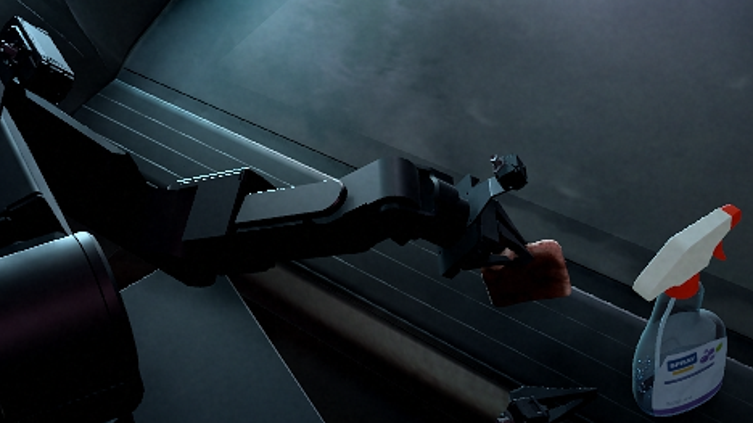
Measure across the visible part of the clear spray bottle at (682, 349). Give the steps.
True size ≈ 9.1 cm
Opposite edges: (635, 349), (727, 349)
Size in pixels = 727 - 635 = 92 px
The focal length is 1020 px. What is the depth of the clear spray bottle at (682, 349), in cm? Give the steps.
Distance = focal length · true size / size in pixels = 1020 · 9.1 / 92 = 100.9 cm
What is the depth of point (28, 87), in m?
0.823
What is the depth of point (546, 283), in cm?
115.2
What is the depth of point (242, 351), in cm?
133.1
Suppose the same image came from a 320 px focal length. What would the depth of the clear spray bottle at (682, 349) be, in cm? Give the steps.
Distance = focal length · true size / size in pixels = 320 · 9.1 / 92 = 31.7 cm
